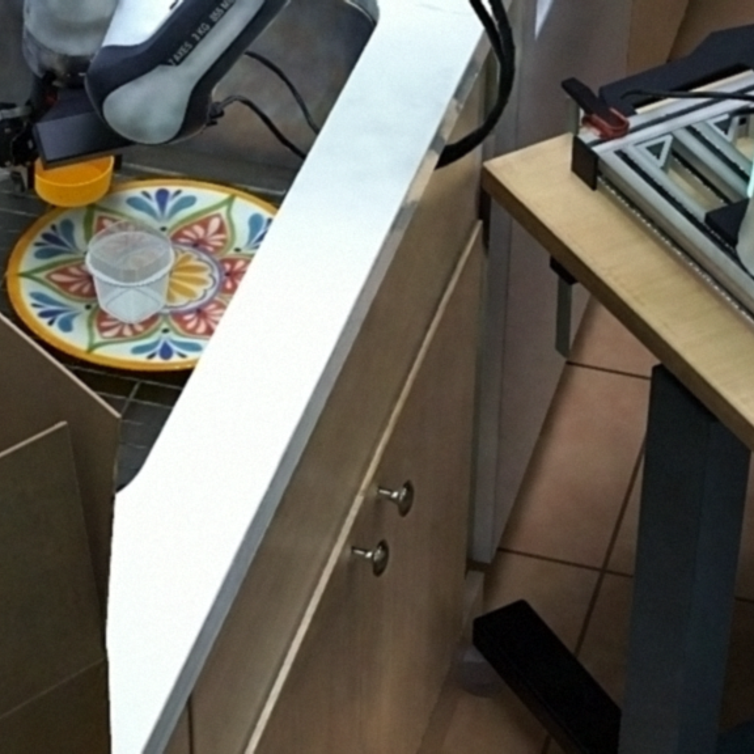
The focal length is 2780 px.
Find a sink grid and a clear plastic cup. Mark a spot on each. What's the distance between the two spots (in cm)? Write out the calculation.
Sink grid: pixel (17, 191), depth ≈ 253.4 cm
Clear plastic cup: pixel (126, 258), depth ≈ 237.6 cm
Difference in the image plane ≈ 13.1 cm
Depth difference = 253.4 - 237.6 = 15.8 cm
Total distance = √(difference in the image plane² + depth difference²) = √(13.1² + 15.8²) = 20.5 cm
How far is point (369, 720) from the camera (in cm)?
248.3
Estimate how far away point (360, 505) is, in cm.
226.1
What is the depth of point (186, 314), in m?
2.362
